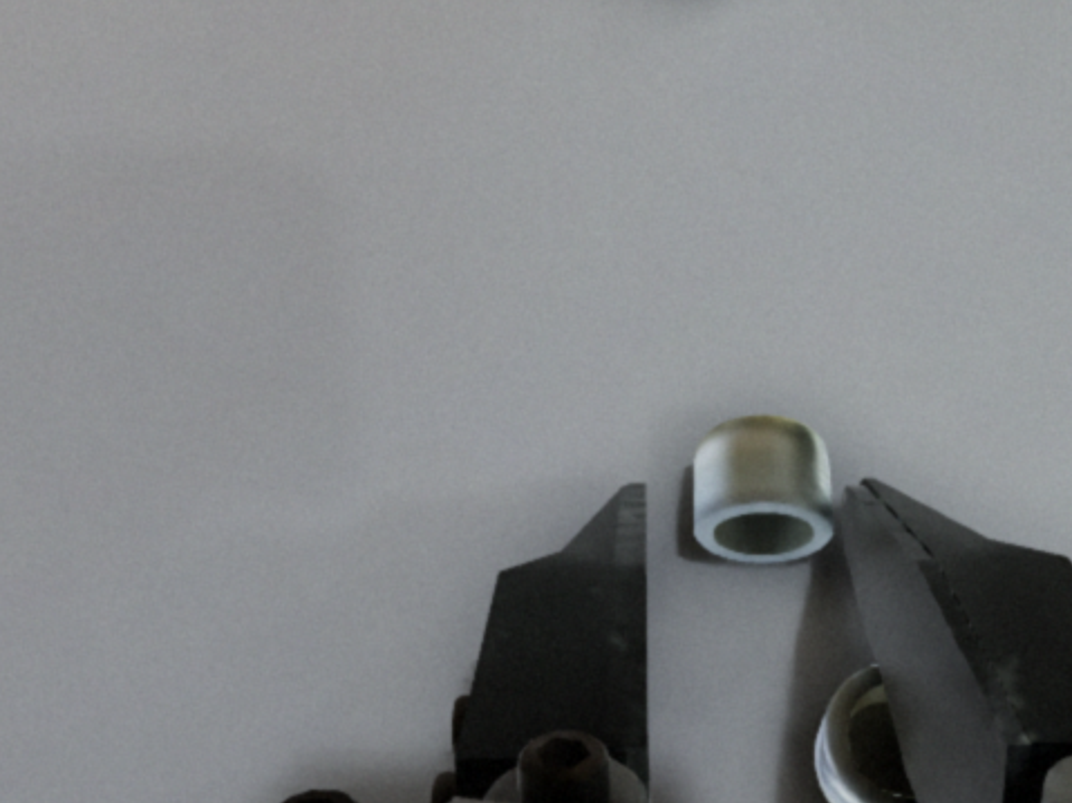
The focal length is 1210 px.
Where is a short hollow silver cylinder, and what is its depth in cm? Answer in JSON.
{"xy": [750, 493], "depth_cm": 12.4}
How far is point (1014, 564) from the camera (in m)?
0.098
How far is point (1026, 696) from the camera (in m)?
0.080
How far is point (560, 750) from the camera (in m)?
0.069
